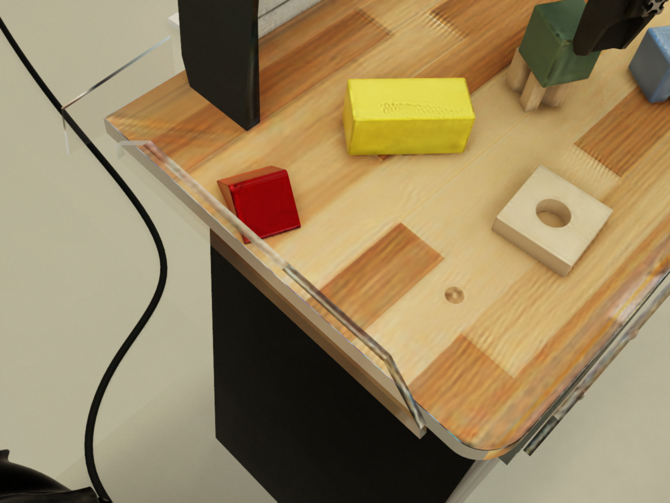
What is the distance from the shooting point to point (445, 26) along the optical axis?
0.472 meters

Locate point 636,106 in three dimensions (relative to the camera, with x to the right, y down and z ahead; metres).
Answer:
(0.169, -0.081, 0.450)

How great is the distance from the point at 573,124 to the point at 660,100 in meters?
0.056

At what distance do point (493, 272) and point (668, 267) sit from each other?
0.287 feet

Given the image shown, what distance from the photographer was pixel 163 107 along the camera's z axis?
1.372 ft

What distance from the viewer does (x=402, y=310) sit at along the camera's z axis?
364mm

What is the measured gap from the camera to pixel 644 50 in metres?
0.447

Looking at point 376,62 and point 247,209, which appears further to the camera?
point 376,62

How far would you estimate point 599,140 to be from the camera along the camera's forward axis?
433 millimetres

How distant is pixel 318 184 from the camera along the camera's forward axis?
39.9 cm

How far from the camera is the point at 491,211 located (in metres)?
0.400

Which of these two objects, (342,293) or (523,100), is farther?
(523,100)

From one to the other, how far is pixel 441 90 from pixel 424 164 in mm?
38

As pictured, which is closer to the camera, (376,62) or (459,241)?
(459,241)

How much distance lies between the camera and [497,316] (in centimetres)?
36.7

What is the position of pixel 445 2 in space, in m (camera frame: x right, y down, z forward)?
(0.067, -0.150, 0.484)

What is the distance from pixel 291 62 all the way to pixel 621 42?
17.2 centimetres

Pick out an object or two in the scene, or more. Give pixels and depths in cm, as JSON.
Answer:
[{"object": "square wooden block", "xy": [540, 193], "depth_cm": 39.4}, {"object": "yellow block", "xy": [409, 106], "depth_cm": 39.6}, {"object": "red triangular block", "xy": [266, 211], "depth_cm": 37.6}]
